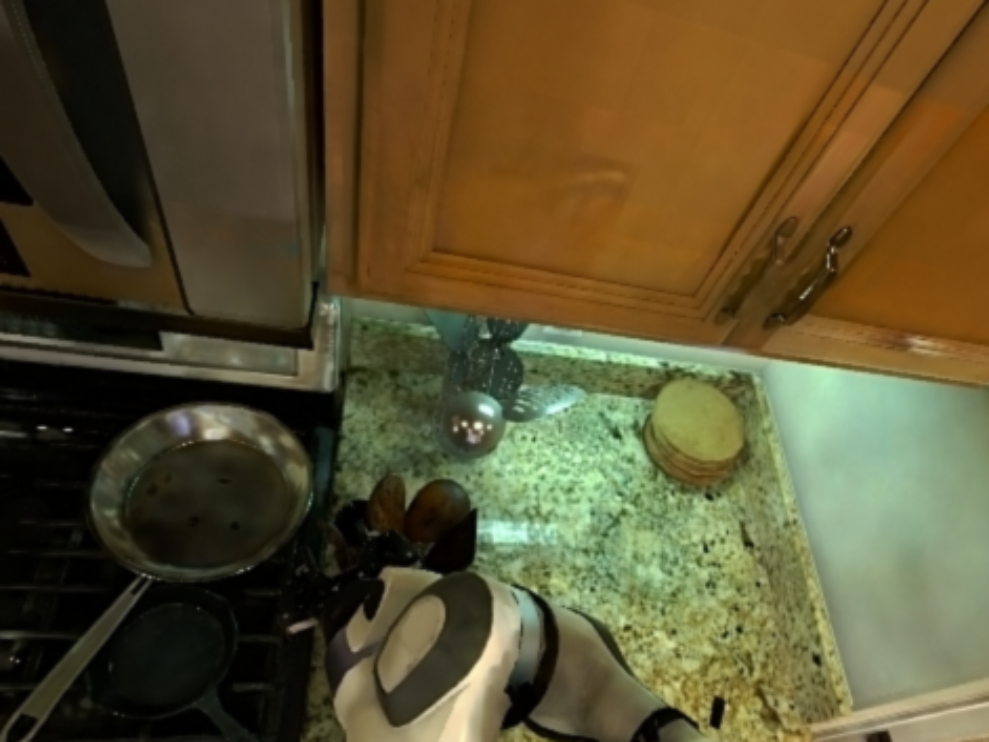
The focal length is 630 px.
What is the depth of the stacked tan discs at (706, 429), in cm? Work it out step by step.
Physical size ~ 17.6 cm
Endpoints: (664, 386), (733, 456)
Size in pixels = sqrt((733 - 664)**2 + (456 - 386)**2) = 98 px
Depth = focal length * physical size / size in pixels = 630 * 17.6 / 98 = 113.1 cm
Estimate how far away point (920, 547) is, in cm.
84.1
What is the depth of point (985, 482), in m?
0.760
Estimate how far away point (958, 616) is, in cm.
77.8
